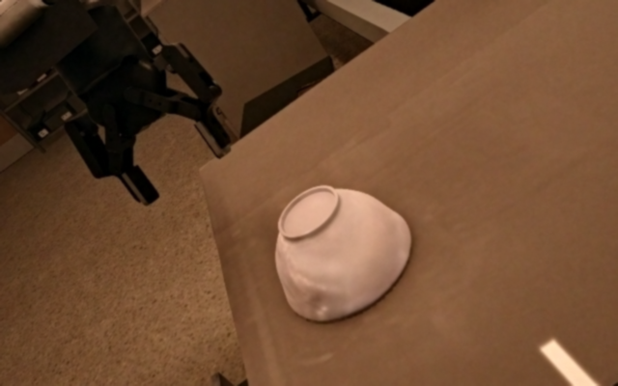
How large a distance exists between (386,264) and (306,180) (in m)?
0.221

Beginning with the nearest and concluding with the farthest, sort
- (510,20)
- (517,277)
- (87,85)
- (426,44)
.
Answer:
(517,277)
(87,85)
(510,20)
(426,44)

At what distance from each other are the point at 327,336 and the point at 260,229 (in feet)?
0.667

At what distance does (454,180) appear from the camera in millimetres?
509

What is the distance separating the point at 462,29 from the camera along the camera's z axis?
714 millimetres

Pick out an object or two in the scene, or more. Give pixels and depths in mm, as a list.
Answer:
- white bowl [339, 244]: 445 mm

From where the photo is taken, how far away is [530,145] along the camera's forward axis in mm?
489

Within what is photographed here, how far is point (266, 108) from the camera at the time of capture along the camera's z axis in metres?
1.555

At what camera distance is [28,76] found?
428mm

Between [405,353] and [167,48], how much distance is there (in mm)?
310

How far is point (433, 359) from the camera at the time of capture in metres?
0.386

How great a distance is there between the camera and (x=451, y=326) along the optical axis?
397mm

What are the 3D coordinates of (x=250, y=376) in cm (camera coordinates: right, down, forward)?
(-5.0, 15.6, 46.9)

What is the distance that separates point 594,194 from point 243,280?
1.106 ft

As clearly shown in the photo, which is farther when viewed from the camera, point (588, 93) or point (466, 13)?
point (466, 13)

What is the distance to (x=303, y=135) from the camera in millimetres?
739

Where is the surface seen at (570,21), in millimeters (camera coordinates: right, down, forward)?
(282, -185, 595)

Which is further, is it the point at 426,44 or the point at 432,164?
the point at 426,44
